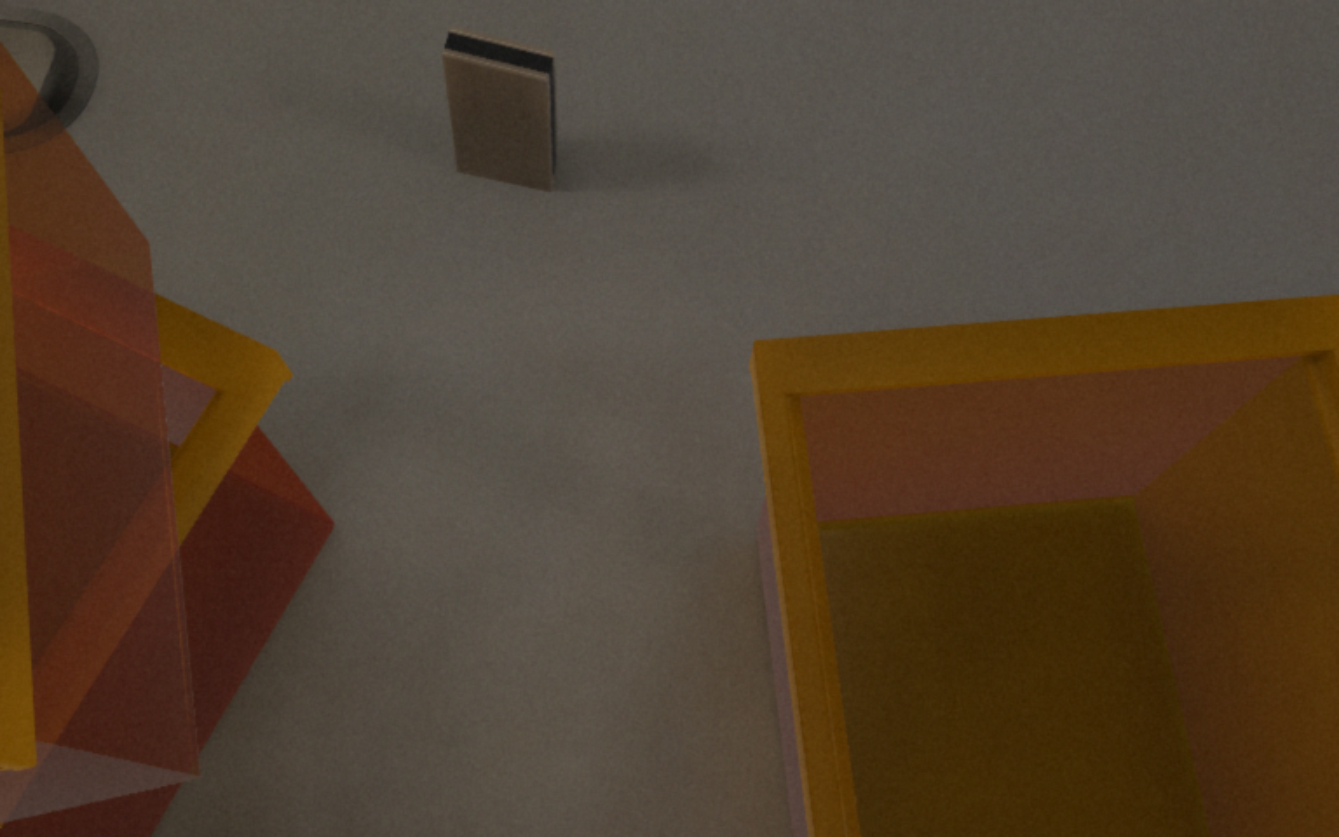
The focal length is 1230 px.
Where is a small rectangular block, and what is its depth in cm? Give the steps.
Location: (520, 77)
Opposite edges: (449, 108), (556, 108)
Size in the image = 556 - 449 = 107 px
True size ≈ 3.8 cm
Depth = focal length × true size / size in the image = 1230 × 3.8 / 107 = 43.7 cm
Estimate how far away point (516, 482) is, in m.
0.420
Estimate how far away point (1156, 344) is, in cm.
30.2
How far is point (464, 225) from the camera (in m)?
0.453
